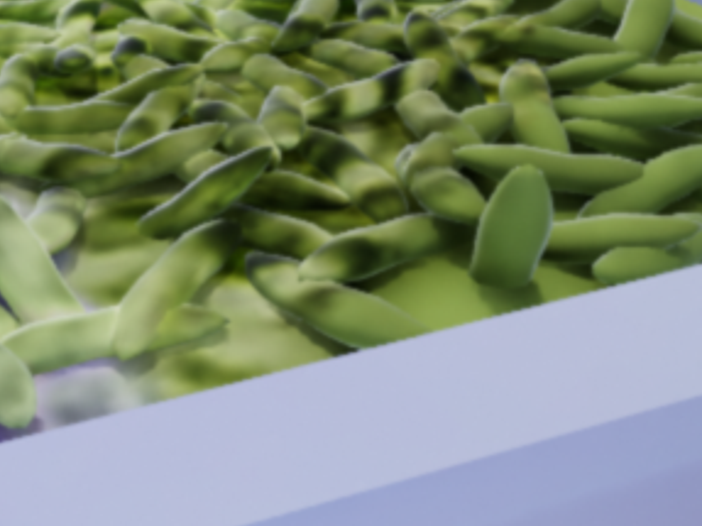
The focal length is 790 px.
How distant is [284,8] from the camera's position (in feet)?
0.862

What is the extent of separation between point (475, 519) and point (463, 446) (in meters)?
0.010

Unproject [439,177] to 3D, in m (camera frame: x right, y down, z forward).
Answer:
(0.016, -0.017, 0.166)

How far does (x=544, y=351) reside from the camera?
0.082m

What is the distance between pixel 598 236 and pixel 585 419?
8.7 cm

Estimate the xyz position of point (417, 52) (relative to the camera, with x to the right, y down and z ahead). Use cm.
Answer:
(1.5, -5.4, 21.9)

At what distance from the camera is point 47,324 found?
0.131m

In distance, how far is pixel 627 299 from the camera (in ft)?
0.292

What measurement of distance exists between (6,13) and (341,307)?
180mm

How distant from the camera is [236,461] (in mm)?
68

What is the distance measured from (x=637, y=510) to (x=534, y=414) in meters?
0.084

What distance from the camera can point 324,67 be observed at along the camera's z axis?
229 mm

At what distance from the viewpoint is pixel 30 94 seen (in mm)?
201

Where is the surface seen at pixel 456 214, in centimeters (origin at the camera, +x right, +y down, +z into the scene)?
(1.9, -0.9, 15.6)

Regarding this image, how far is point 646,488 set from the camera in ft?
0.453

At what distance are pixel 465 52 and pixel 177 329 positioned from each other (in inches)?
5.11

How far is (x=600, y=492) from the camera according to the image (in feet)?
0.430

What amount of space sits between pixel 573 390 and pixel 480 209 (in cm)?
8.1
